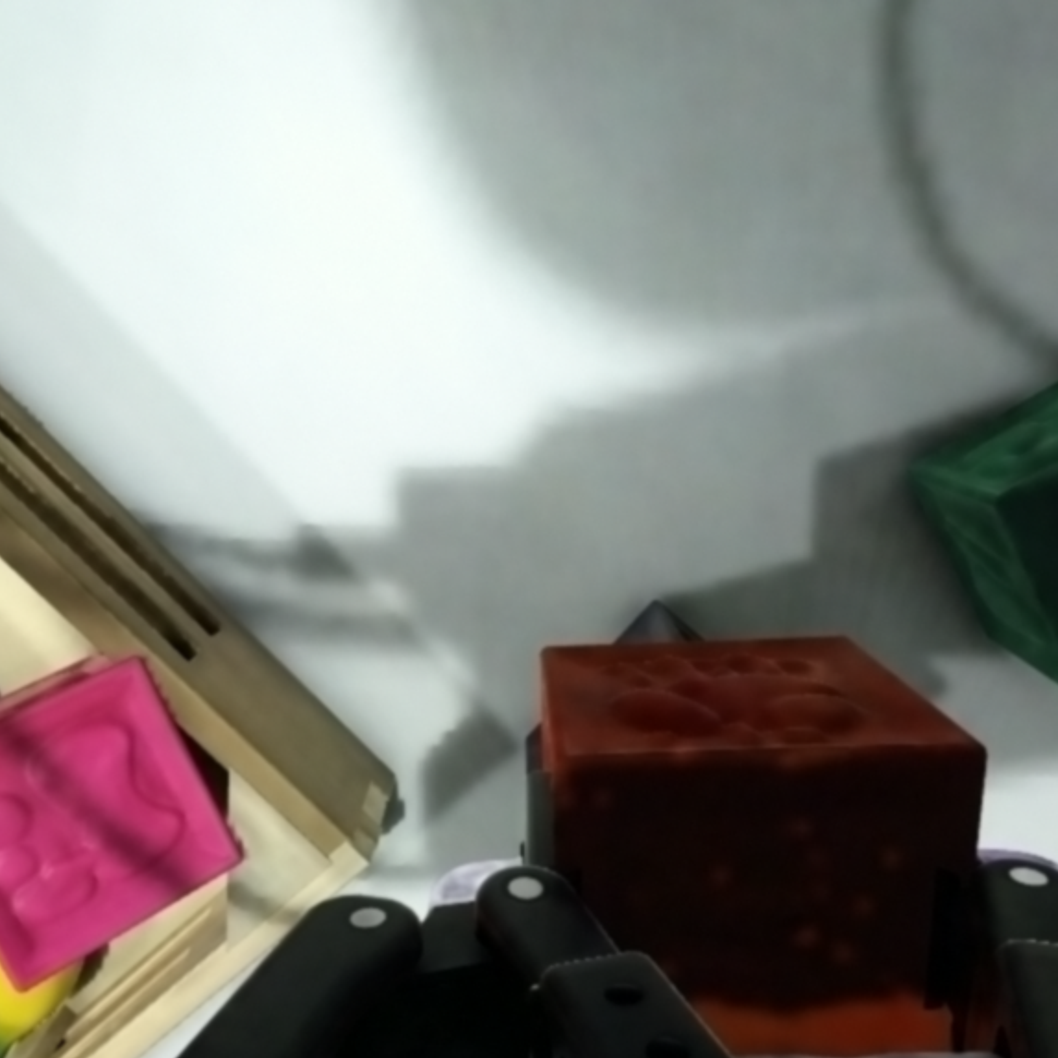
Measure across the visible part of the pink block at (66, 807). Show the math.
Real size ≈ 5.9 cm
Edge pixels: (1, 698), (136, 924)
Size in pixels = √((136 - 1)² + (924 - 698)²) = 263 px
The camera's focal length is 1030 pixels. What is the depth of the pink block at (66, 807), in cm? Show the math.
Distance = focal length × real size / size in pixels = 1030 × 5.9 / 263 = 23.1 cm
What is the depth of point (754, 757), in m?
0.126
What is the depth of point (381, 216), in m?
0.247
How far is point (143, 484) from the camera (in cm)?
26.8
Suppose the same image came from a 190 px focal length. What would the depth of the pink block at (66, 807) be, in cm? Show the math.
Distance = focal length × real size / size in pixels = 190 × 5.9 / 263 = 4.3 cm
